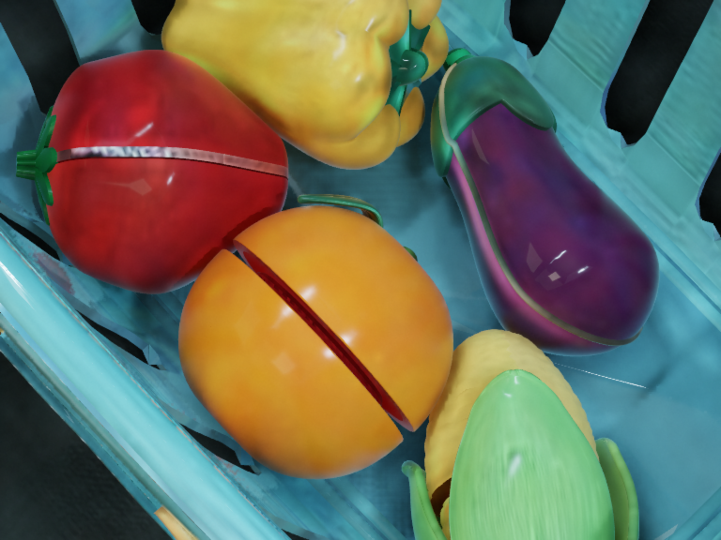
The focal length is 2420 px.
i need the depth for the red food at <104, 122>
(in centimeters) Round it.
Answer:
Roughly 52 centimeters
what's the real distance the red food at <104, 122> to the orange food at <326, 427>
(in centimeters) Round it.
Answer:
Roughly 8 centimeters
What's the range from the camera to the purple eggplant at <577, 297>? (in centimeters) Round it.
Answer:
Roughly 53 centimeters
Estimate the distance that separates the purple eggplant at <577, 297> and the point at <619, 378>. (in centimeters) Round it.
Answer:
Roughly 4 centimeters
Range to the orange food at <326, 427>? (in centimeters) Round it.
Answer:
Roughly 51 centimeters
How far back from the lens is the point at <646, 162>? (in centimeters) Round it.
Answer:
Roughly 57 centimeters
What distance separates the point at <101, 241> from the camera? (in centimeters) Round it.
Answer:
Roughly 52 centimeters
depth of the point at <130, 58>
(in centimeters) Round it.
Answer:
Roughly 53 centimeters
